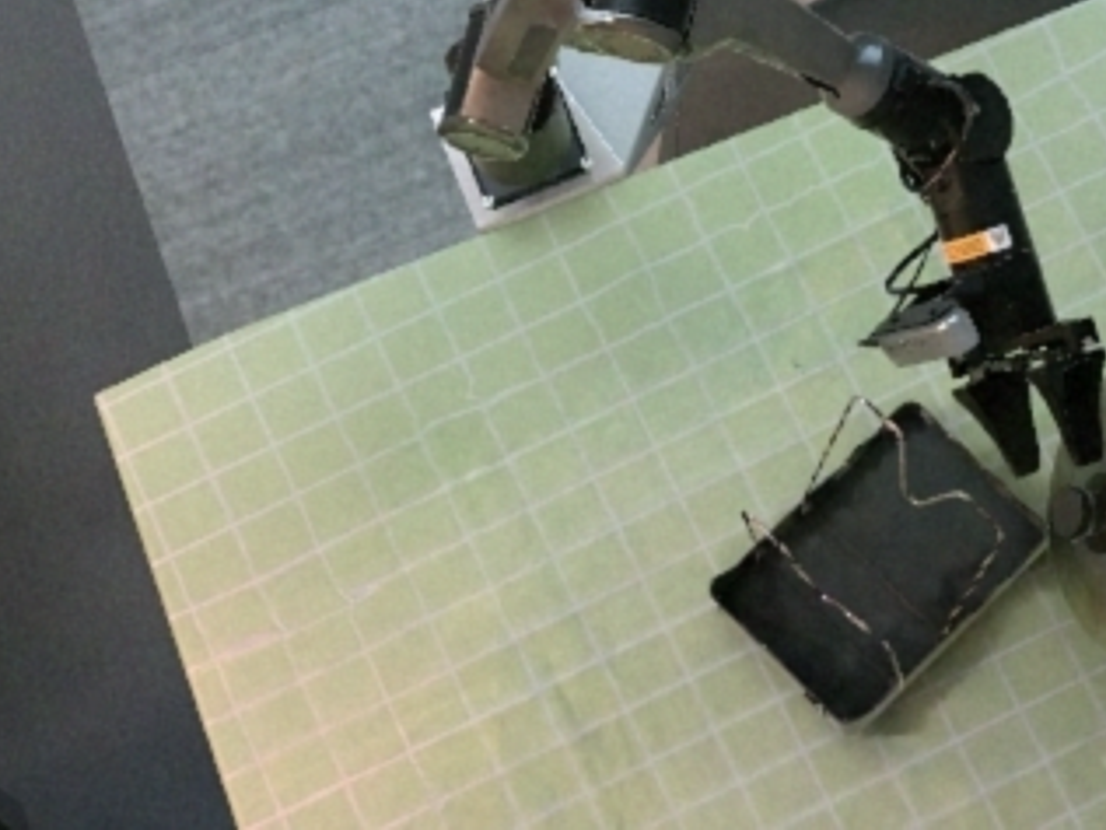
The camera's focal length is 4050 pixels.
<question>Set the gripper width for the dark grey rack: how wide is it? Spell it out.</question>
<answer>twenty centimetres</answer>
